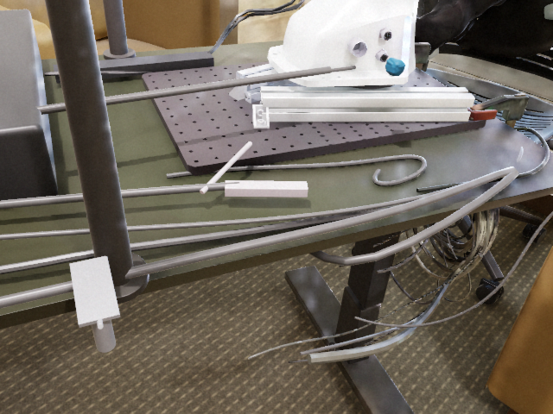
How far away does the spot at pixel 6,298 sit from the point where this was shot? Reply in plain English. Its depth is about 41.4 centimetres.
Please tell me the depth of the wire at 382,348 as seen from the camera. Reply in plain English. Around 58.6 centimetres.
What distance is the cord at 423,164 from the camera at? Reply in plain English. Roughly 66.0 centimetres.
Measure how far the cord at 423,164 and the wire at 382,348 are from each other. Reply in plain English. Roughly 23.9 centimetres in a straight line.
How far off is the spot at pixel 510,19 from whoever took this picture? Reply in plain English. That's 133.3 centimetres.
